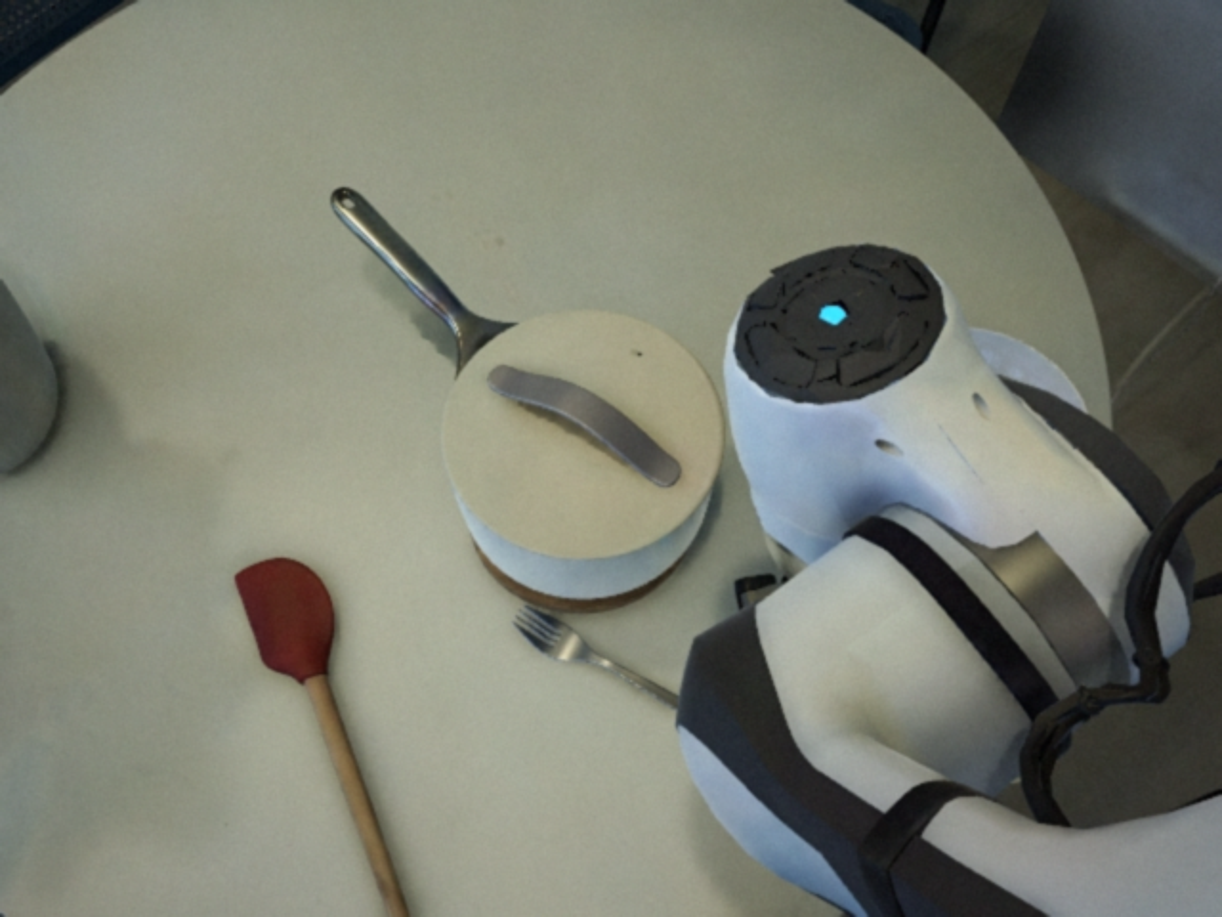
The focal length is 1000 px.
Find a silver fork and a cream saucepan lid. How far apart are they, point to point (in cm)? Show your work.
Silver fork: pixel (568, 644), depth ≈ 76.1 cm
Cream saucepan lid: pixel (644, 446), depth ≈ 68.5 cm
Gap across the image ≈ 16.0 cm
Depth gap = 76.1 − 68.5 = 7.6 cm
Straight-line distance = √(gap across the image² + depth gap²) = √(16.0² + 7.6²) = 17.7 cm
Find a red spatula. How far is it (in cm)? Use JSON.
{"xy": [270, 595], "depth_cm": 76.8}
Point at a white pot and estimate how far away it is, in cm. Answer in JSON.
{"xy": [592, 583], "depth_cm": 70.9}
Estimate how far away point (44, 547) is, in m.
0.80
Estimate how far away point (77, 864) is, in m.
0.69
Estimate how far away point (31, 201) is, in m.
0.96
